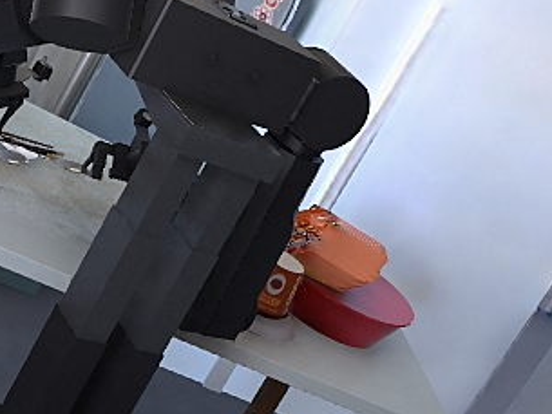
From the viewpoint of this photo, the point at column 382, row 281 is 2.39m away.
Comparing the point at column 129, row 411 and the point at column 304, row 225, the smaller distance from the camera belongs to the point at column 129, row 411.
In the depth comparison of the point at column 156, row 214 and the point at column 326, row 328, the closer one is the point at column 156, row 214.
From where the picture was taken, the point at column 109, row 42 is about 1.51m away.
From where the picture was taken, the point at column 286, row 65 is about 1.62m away.
